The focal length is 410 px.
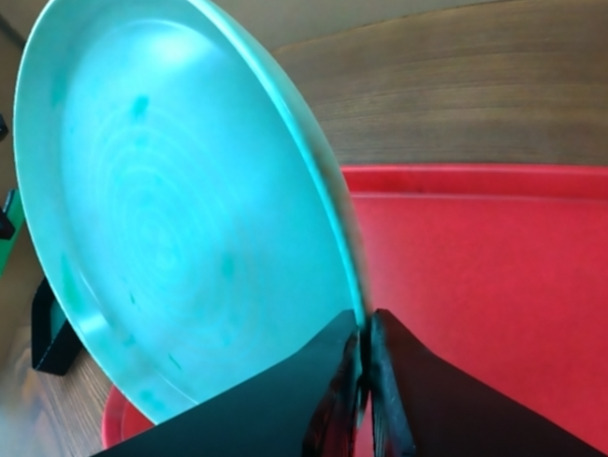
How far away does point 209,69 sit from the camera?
0.321 ft

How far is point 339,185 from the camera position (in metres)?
0.074

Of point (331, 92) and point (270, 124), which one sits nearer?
point (270, 124)

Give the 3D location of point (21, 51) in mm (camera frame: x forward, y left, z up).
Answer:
(649, 598, 355)

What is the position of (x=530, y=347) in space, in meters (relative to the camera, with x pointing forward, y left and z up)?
(0.172, -0.111, -0.060)

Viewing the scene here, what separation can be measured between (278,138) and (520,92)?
0.822 feet

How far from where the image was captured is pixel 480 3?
35.2cm

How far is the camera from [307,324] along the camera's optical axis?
0.112m

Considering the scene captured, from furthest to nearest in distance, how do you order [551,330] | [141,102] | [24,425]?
1. [24,425]
2. [551,330]
3. [141,102]

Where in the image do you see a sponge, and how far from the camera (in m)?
(12,207), 0.348 m

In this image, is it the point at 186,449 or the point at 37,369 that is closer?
the point at 186,449

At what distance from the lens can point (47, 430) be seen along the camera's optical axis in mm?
423

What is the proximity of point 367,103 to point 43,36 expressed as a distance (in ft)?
0.962

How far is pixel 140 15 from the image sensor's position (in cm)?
10.6

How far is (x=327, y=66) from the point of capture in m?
0.445

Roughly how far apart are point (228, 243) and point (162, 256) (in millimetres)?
39

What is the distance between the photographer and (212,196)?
0.114 metres

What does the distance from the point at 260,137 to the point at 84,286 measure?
0.493ft
